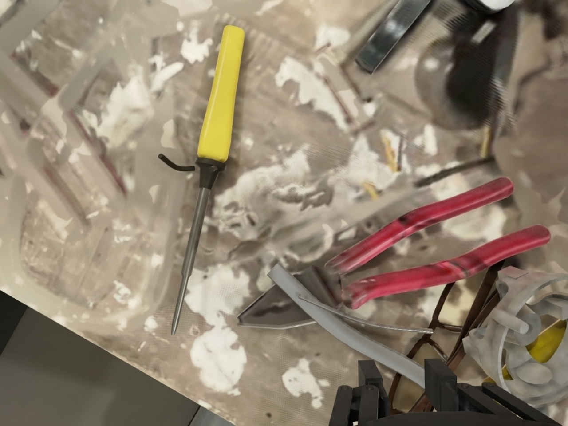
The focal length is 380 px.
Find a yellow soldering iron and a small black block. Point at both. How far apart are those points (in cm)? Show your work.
Yellow soldering iron: pixel (214, 158), depth ≈ 26.6 cm
Small black block: pixel (403, 13), depth ≈ 26.2 cm
Offset across the image ≈ 16.3 cm
Depth offset = 26.6 − 26.2 = 0.4 cm
Distance = √(offset across the image² + depth offset²) = √(16.3² + 0.4²) = 16.3 cm
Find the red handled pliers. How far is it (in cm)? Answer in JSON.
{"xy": [317, 285], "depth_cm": 26.6}
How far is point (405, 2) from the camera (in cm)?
26.1
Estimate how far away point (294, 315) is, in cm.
26.1
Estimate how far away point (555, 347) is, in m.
0.256
